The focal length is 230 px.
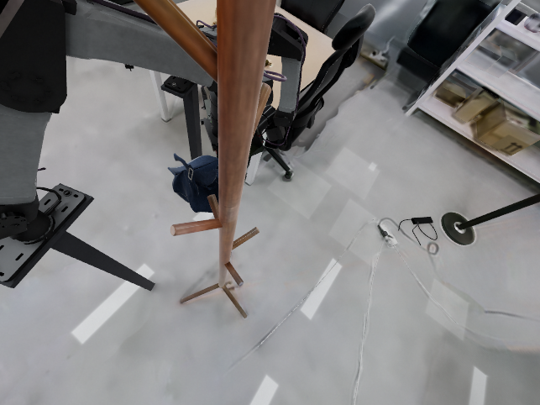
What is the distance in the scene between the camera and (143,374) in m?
1.152

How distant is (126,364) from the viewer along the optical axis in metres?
1.154

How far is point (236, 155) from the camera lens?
0.217 m

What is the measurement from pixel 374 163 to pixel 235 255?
62.36 inches

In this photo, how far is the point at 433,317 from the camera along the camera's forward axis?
1.615 metres

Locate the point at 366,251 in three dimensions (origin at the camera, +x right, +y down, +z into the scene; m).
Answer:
(0.732, 0.363, 1.727)

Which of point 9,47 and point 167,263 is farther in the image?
point 167,263

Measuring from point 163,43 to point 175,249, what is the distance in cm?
134.4

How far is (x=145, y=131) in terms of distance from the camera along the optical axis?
1772 mm

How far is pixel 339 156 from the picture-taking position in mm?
2110

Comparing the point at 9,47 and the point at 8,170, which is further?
the point at 8,170

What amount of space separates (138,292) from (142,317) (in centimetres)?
13.0

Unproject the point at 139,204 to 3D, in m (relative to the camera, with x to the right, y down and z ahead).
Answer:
(-0.870, 0.007, 1.512)

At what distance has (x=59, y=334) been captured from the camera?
114.6 cm

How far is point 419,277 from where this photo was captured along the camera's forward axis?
172.7 centimetres

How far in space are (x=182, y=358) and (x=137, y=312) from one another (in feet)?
1.128

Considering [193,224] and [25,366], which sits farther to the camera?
[25,366]

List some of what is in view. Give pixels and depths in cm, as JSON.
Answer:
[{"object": "office chair", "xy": [347, 41], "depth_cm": 91.3}]
